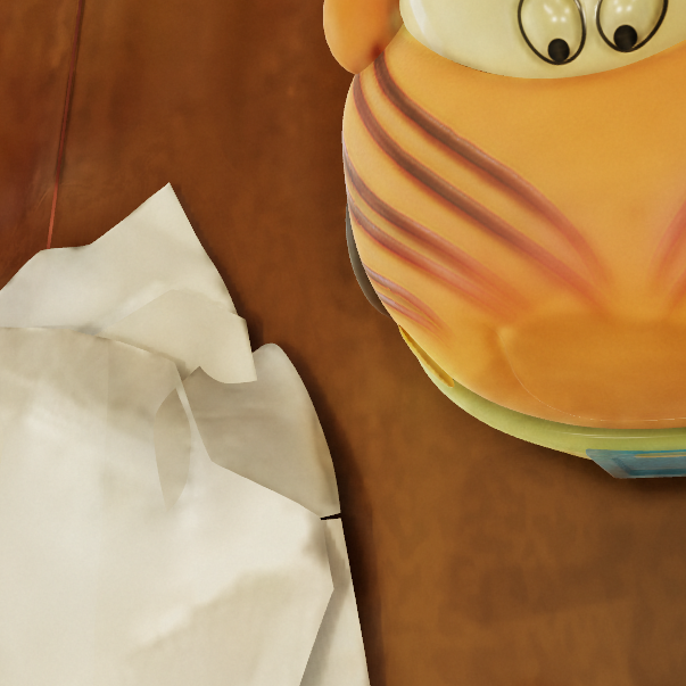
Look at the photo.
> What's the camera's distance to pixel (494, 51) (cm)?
~11.5 centimetres
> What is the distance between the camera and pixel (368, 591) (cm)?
~17.1 centimetres
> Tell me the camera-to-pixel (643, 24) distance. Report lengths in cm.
~10.7 centimetres
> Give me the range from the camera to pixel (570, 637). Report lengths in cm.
~15.4 centimetres
